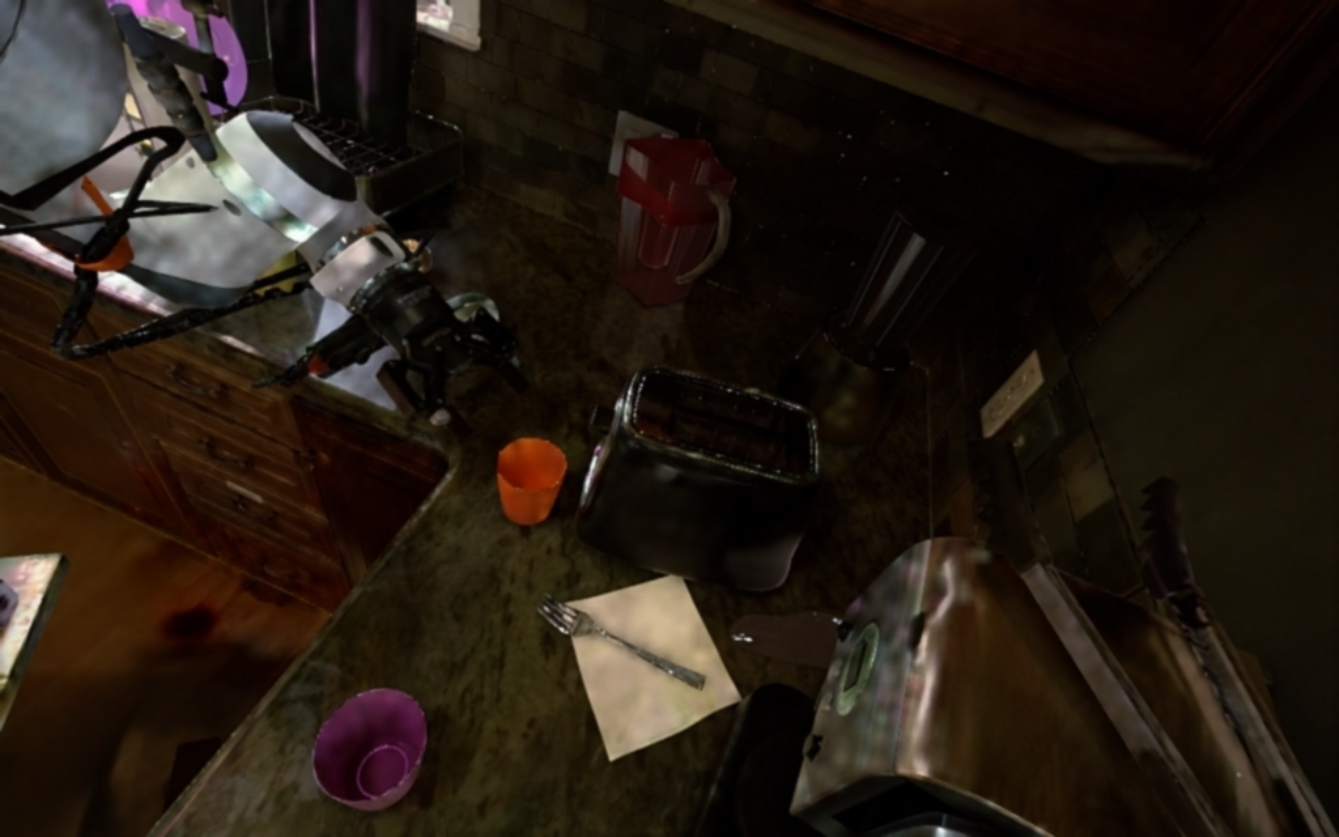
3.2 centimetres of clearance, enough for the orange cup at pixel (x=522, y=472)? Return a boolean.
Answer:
false
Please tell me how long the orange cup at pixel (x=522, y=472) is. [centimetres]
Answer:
10 centimetres
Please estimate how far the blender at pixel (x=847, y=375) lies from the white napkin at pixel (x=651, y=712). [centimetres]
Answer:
54 centimetres
